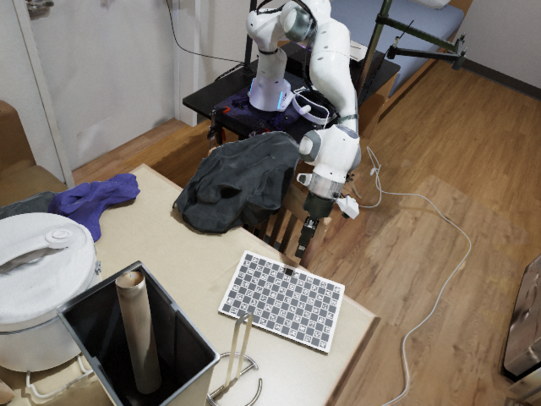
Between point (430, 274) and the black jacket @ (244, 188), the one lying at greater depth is point (430, 274).
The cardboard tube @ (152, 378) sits 0.7 m from the camera.
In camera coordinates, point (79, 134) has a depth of 2.2 m.
